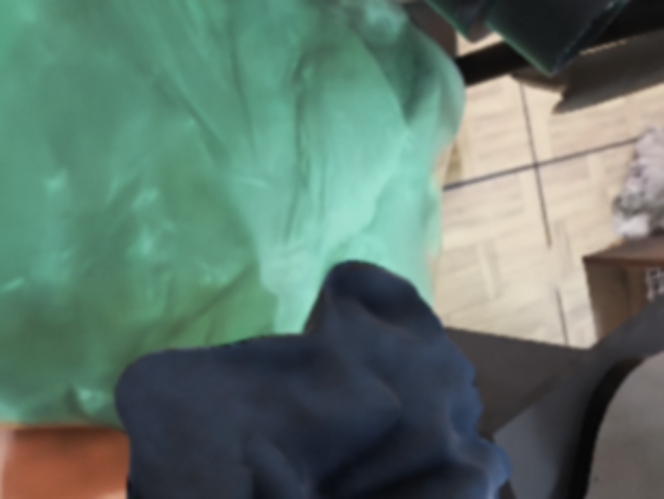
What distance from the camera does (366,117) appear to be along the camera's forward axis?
36.3cm

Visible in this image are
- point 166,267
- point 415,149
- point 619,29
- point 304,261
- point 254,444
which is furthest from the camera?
point 619,29

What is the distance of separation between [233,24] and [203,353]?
19.6cm

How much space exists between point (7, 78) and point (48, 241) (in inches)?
2.66

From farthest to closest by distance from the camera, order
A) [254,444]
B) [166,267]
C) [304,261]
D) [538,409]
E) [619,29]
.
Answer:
[619,29] > [538,409] > [304,261] > [166,267] > [254,444]

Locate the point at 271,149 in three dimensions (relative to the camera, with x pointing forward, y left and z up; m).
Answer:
(0.340, 0.031, 0.049)

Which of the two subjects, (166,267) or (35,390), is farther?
(166,267)

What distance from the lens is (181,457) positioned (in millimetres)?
162

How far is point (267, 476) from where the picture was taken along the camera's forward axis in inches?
6.20

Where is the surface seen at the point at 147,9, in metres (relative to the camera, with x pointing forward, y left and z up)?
(0.292, 0.081, 0.104)

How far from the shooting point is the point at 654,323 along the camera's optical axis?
50.8 centimetres

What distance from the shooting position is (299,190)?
0.35 meters

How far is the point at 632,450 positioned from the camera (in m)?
0.43

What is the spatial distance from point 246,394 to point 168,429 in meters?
0.02

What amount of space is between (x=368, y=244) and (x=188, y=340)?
107 mm

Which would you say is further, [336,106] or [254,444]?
[336,106]

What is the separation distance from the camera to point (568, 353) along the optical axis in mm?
605

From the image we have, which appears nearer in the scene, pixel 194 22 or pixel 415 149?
pixel 194 22

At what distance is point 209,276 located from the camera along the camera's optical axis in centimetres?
31.5

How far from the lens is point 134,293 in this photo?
29.4cm

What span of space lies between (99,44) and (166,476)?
19.5 centimetres

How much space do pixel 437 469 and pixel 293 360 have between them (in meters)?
0.05

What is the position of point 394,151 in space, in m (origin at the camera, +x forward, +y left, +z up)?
(0.374, -0.031, 0.052)
